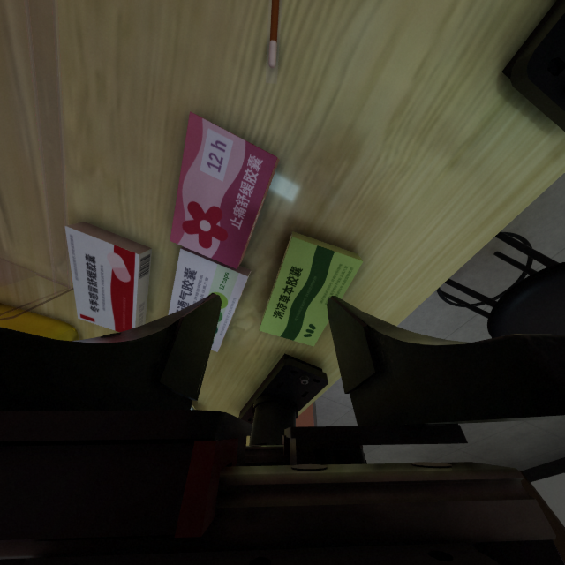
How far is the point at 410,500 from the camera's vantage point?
0.085 feet

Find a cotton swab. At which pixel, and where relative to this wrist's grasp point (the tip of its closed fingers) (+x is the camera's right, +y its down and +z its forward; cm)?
(272, 29), offset (0.0, -17.4, -1.7)

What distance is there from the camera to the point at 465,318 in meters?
1.096

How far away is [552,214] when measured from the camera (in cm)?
81.9

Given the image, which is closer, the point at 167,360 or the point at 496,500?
the point at 496,500

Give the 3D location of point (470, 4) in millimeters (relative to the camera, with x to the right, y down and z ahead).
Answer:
(116, -171, 118)

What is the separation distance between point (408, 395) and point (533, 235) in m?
1.372

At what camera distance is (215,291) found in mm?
213

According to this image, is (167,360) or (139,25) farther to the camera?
(139,25)

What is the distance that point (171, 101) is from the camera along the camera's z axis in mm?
150

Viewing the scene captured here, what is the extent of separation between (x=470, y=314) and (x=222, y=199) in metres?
1.467

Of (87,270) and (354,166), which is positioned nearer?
(354,166)

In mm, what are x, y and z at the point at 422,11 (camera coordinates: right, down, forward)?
(88, -170, 121)

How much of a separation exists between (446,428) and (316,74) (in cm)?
21.4

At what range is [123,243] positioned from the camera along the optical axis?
19.7 centimetres

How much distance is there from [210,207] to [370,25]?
0.533ft

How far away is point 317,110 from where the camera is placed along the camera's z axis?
14.7 centimetres

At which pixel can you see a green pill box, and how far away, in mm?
[311, 289], 199 mm

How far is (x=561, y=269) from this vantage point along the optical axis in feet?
1.589
